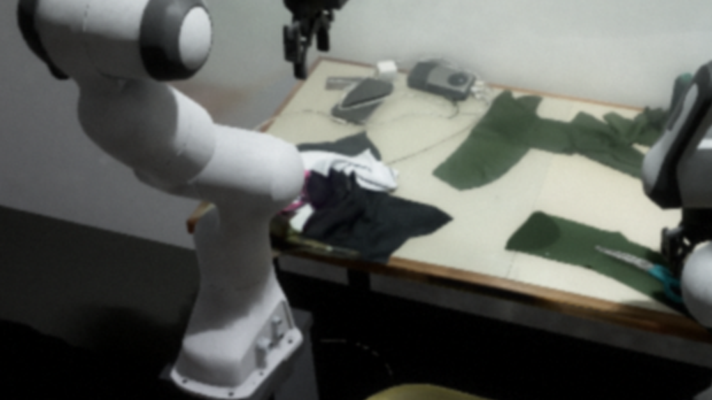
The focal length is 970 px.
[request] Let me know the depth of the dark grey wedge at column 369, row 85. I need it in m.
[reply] 2.16
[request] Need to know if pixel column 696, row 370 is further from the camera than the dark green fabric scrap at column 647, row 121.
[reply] Yes.
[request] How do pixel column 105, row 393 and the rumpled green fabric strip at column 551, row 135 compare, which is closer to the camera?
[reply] rumpled green fabric strip at column 551, row 135
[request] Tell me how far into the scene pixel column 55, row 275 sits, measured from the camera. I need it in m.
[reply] 2.88
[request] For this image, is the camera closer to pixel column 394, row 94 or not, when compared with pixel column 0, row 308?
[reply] Yes.
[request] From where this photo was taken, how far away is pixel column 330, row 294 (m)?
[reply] 2.74
